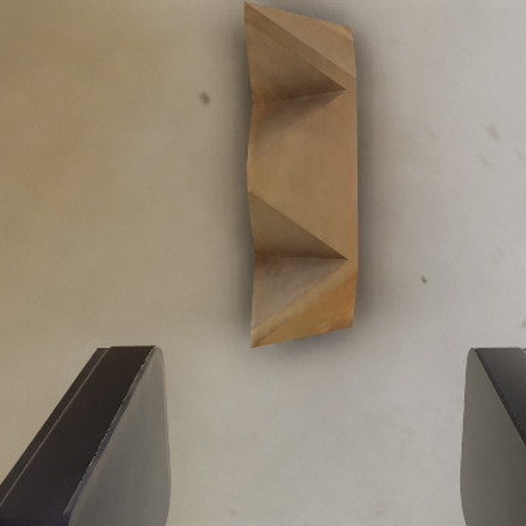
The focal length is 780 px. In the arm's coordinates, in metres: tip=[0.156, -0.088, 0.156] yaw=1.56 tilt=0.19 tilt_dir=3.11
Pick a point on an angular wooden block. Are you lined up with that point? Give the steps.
Angular wooden block: pixel (315, 208)
Going straight down, the gripper lands at: (316, 331)
Error right in the image ≈ 0.001 m
Error up in the image ≈ 0.025 m
Image right, in the arm's axes = (cos(yaw), sin(yaw)) = (cos(1.56), sin(1.56)) = (0.011, 1.000)
Image up, in the arm's axes = (-sin(yaw), cos(yaw)) = (-1.000, 0.011)
Move = error right × image right + error up × image up = 0.001 × (0.011, 1.000) + 0.025 × (-1.000, 0.011) = (-0.025, 0.001) m
Goal = tip + move = (0.156, -0.088) + (-0.025, 0.001) = (0.131, -0.087) m
Distance to move = √((-0.025)² + 0.001²) = 0.025 m
Lined up (within 0.02 m)? 0.025 ≥ 0.02, so no
